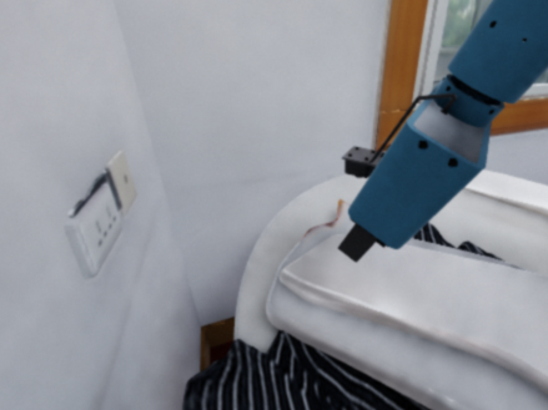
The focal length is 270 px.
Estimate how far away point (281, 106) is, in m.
0.758
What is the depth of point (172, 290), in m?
0.671
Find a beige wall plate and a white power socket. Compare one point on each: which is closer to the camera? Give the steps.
Beige wall plate: pixel (121, 170), depth ≈ 44.5 cm
White power socket: pixel (102, 231), depth ≈ 33.7 cm
Compare the depths: 33.7 < 44.5
Answer: white power socket
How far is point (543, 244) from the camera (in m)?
0.464
